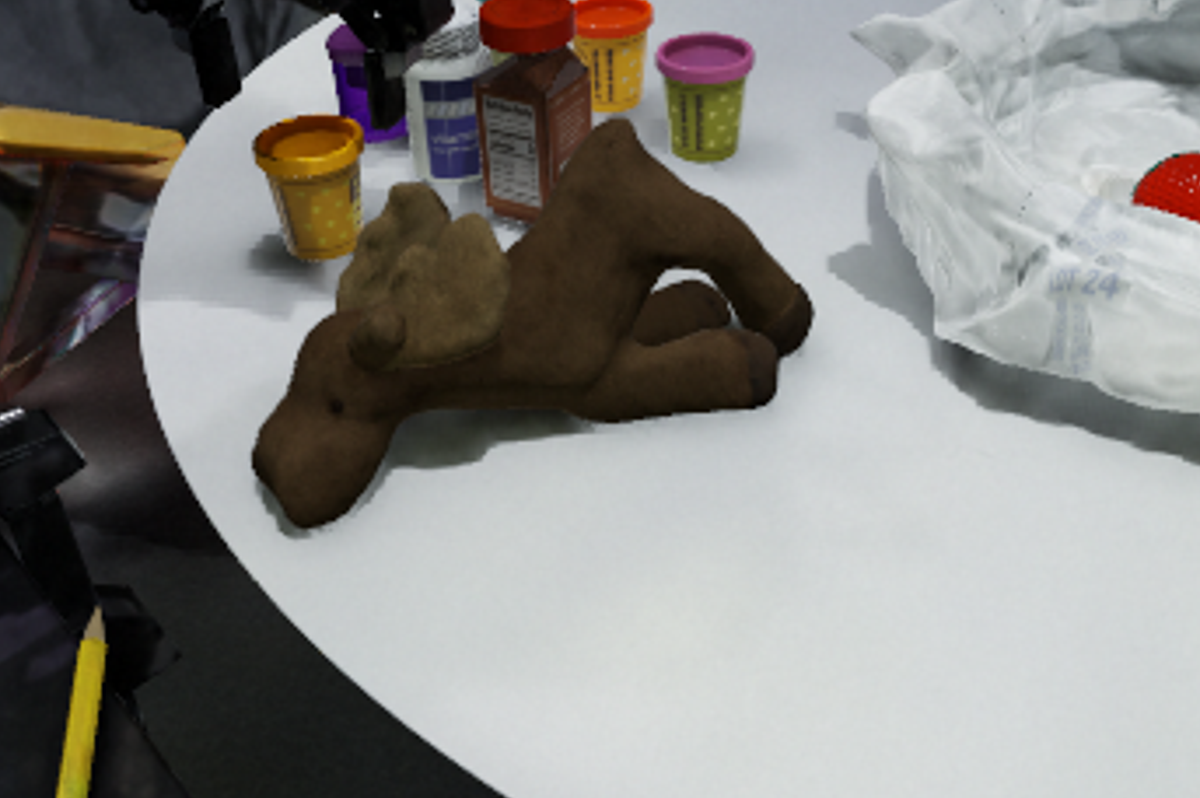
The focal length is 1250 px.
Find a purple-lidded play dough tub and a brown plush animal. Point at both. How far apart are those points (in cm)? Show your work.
Purple-lidded play dough tub: at (701, 110), depth ≈ 63.9 cm
Brown plush animal: at (547, 337), depth ≈ 44.9 cm
Difference across the image ≈ 12.7 cm
Depth difference = 63.9 - 44.9 = 19.0 cm
Distance = √(difference across the image² + depth difference²) = √(12.7² + 19.0²) = 22.9 cm
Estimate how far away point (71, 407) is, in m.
1.714
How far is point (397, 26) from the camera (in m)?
0.518
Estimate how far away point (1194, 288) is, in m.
0.416
